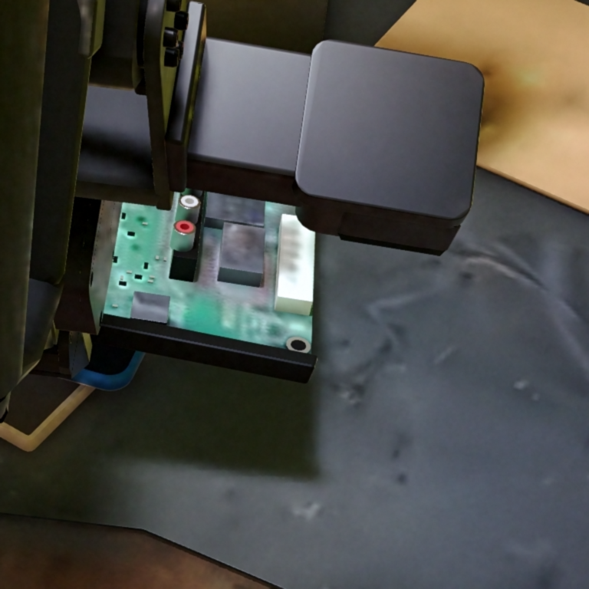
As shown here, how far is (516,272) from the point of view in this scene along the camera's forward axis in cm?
78.5

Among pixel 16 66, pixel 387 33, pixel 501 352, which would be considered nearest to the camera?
pixel 16 66

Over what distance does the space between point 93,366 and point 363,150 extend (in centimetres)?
23.2

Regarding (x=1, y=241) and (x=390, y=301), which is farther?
(x=390, y=301)

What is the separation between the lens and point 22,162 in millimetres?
378

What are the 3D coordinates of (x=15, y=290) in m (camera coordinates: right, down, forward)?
(-0.055, -0.001, 0.387)

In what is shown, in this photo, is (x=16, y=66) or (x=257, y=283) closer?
(x=16, y=66)

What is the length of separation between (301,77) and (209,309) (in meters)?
0.187

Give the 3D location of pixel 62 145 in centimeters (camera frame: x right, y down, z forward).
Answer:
(-5.2, -3.3, 44.0)

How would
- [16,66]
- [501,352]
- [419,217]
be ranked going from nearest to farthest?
[16,66], [419,217], [501,352]

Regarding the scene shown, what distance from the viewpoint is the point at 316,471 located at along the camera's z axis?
707 mm

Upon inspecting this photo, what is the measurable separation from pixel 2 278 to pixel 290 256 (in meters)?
0.331

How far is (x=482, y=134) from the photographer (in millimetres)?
836

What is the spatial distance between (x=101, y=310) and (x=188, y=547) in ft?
0.442

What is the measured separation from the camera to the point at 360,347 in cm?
75.1

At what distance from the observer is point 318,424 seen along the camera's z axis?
2.369 feet

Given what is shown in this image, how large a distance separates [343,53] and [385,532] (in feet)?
0.747

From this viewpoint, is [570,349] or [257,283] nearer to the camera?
[257,283]

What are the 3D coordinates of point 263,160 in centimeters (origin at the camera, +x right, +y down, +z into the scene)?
(-0.8, -3.4, 50.4)

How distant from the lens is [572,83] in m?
0.864

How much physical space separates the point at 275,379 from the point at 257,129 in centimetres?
24.1

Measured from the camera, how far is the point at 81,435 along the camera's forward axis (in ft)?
2.330

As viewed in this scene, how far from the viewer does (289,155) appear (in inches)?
19.90
